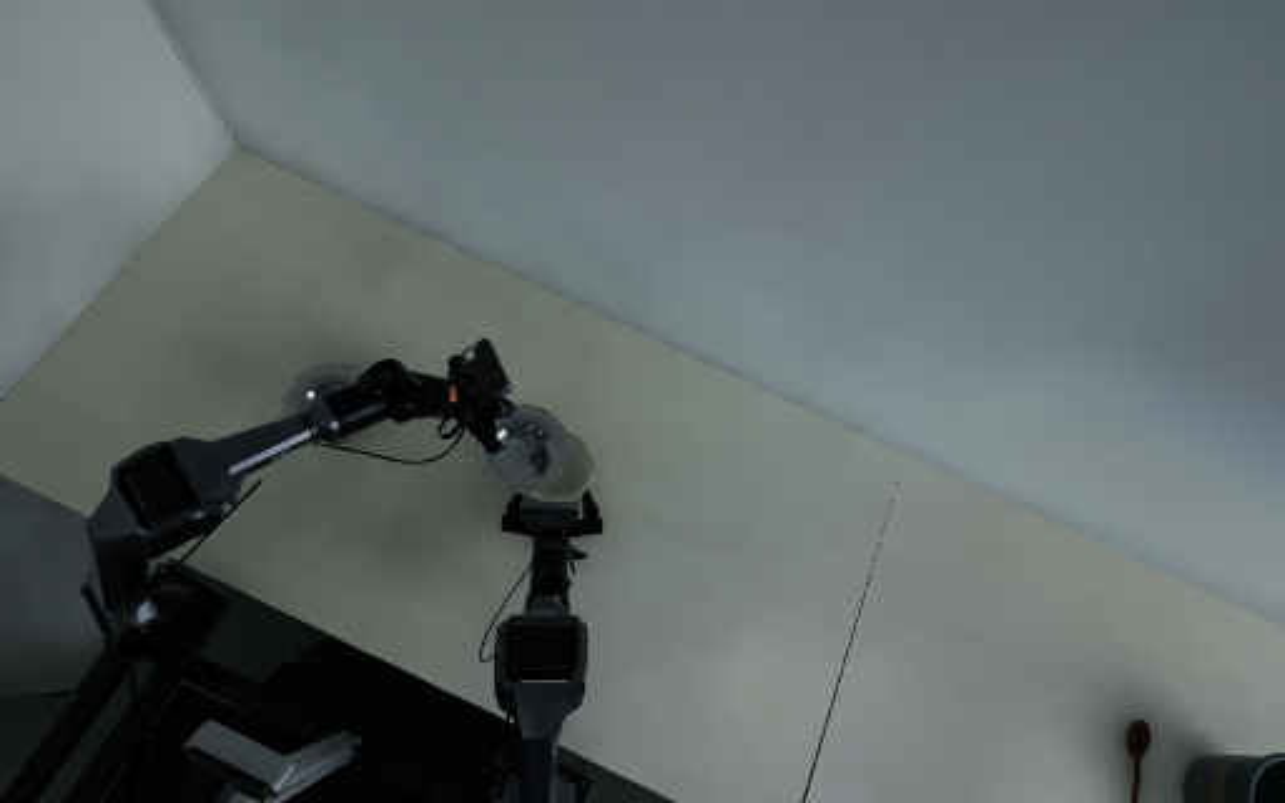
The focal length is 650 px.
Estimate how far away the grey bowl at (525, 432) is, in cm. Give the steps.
Real size ≈ 14.0 cm
Edge pixels: (487, 476), (561, 426)
Size in pixels = √((561 - 487)² + (476 - 426)²) = 89 px
Distance = focal length · real size / size in pixels = 650 · 14.0 / 89 = 102.2 cm
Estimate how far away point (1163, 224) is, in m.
0.642
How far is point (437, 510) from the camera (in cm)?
109.6
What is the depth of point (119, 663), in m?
0.934
